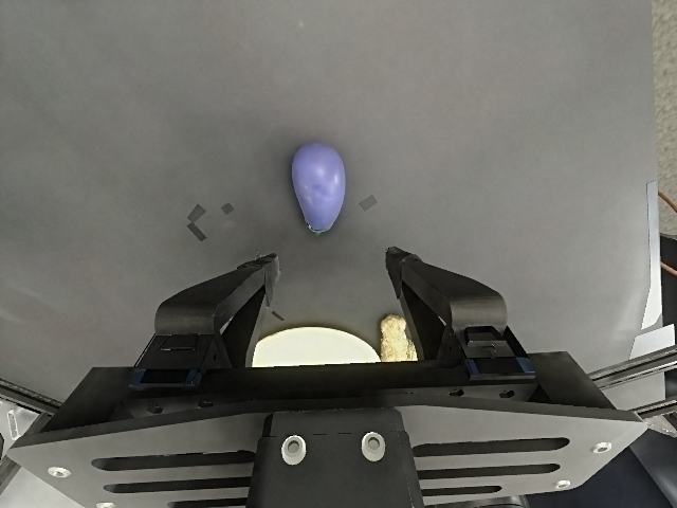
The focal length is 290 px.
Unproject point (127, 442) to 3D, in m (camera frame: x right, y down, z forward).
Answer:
(-0.046, 0.041, 0.063)

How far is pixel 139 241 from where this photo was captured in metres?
0.262

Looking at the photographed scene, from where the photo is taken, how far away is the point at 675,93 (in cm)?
87.4

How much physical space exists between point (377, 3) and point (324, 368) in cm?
20.6

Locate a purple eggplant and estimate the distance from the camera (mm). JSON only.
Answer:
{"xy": [310, 180], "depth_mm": 195}

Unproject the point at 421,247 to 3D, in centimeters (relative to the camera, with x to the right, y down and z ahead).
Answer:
(8.0, -0.7, 27.6)

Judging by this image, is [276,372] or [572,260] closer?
[276,372]

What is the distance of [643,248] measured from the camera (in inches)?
11.26

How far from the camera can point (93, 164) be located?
22.1 centimetres

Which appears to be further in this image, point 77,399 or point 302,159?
point 302,159

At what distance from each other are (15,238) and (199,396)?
0.310 meters

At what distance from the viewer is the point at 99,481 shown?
73mm

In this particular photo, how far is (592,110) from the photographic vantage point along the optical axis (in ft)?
0.693

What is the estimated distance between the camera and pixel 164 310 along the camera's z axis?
0.094m

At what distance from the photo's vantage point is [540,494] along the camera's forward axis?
0.579 meters

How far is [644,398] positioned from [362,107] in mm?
635

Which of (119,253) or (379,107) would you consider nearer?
(379,107)

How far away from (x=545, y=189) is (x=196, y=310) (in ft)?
0.921
